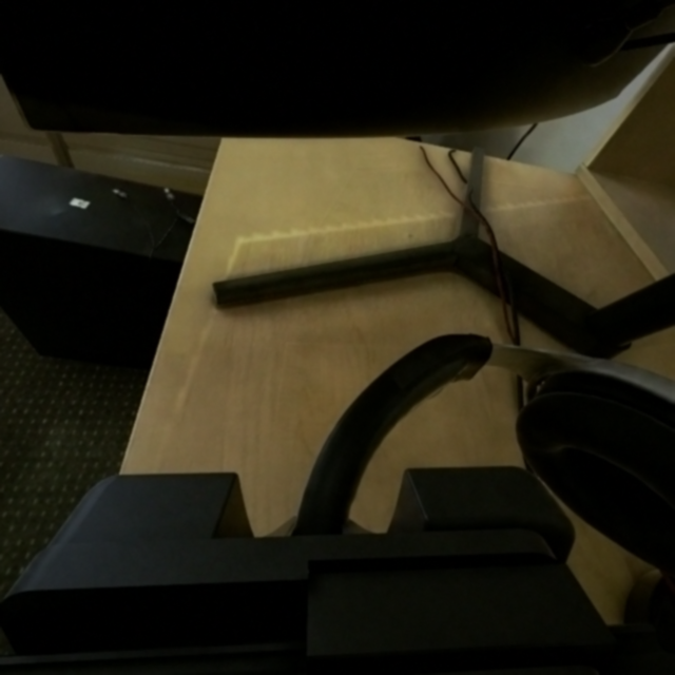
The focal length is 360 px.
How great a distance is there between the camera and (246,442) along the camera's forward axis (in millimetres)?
250

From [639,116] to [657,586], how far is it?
0.644 meters

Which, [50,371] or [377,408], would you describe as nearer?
[377,408]

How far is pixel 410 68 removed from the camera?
233 mm

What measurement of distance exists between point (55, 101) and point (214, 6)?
0.106m

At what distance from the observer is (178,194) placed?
0.835 m

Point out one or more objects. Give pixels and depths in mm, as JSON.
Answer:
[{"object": "cable", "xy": [473, 187], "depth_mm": 493}, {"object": "headphones", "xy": [585, 415], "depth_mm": 150}]

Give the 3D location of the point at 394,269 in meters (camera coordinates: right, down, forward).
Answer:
(0.059, -0.069, 0.371)

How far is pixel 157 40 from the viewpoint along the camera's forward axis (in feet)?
0.610

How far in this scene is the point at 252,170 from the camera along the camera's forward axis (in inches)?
17.38

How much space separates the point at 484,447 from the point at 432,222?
288 millimetres

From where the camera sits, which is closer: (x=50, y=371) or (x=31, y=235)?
(x=31, y=235)

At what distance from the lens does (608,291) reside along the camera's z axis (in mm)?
446

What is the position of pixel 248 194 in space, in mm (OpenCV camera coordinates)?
(-101, -162, 412)

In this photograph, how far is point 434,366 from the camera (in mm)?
158

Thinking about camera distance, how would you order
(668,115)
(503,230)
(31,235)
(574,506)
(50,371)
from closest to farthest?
(574,506) → (503,230) → (668,115) → (31,235) → (50,371)

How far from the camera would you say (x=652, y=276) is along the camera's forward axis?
0.487 m

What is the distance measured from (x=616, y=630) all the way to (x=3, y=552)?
3.670ft
